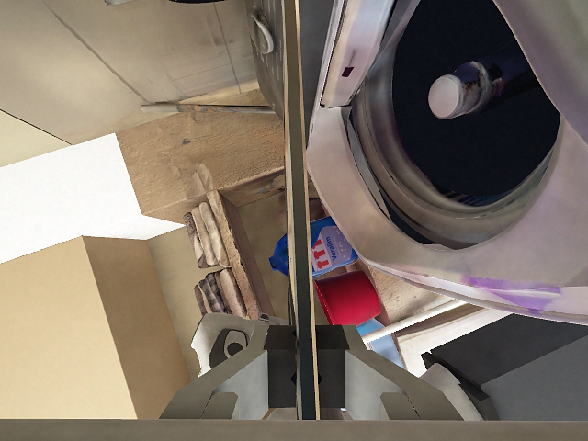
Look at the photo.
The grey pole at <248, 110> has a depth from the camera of 703 millimetres.
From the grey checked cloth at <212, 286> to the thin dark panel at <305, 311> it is 715 millimetres.
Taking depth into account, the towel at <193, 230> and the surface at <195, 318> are 502 millimetres apart.
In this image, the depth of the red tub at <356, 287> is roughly 753 millimetres.
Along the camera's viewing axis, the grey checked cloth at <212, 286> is 712 millimetres out.
